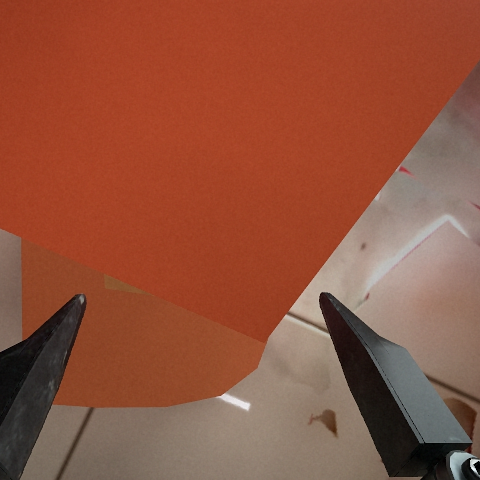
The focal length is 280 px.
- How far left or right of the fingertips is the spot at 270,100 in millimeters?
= right: 30
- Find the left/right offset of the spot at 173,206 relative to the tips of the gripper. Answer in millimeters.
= left: 13
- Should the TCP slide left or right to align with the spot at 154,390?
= left
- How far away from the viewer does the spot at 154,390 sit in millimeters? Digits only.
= 204
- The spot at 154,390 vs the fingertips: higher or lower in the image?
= lower
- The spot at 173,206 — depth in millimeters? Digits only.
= 121
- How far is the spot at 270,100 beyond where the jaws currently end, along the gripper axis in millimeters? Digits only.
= 38
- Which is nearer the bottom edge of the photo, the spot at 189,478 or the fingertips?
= the spot at 189,478
